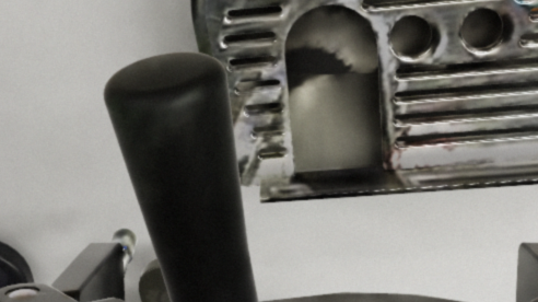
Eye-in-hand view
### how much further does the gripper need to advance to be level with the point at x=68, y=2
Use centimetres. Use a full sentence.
The forward offset of the point at x=68, y=2 from the gripper's fingertips along the approach axis is 21.8 centimetres.

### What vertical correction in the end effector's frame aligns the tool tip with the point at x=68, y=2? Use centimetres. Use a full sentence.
The gripper's vertical error to the point at x=68, y=2, expressed in its own frame, is 6.8 centimetres up.

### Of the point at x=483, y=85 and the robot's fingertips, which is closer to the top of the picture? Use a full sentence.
The point at x=483, y=85 is closer to the top edge than the robot's fingertips.

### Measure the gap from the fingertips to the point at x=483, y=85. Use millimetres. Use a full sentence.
Distance from the claw tips to the point at x=483, y=85 is estimated at 211 millimetres.

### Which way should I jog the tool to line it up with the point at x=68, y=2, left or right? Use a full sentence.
With the gripper as reference, the point at x=68, y=2 sits to the left.

